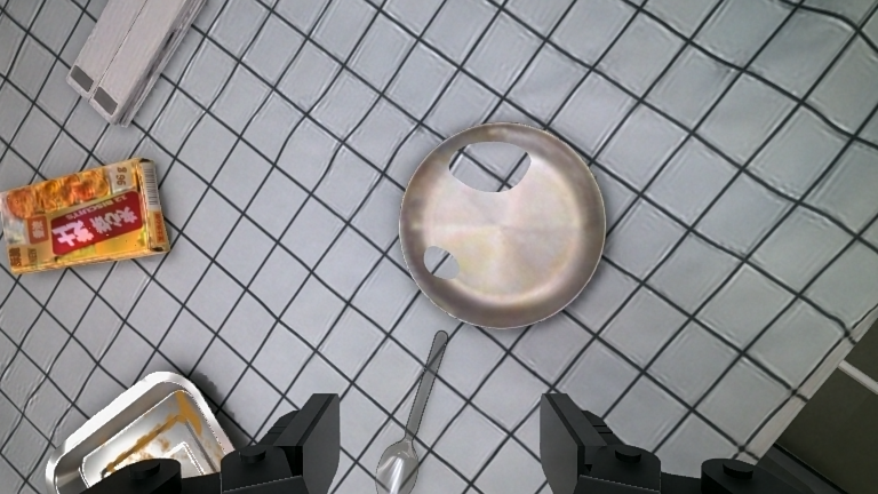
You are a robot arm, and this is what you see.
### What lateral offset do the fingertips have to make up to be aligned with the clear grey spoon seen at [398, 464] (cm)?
3.1 centimeters left

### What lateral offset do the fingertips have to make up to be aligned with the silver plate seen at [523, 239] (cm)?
5.8 centimeters right

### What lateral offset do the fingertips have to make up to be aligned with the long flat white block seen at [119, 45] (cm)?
25.9 centimeters left

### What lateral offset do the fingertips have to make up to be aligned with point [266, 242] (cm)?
13.6 centimeters left

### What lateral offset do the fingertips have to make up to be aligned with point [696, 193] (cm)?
16.5 centimeters right

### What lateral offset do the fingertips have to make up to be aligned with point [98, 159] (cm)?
29.3 centimeters left

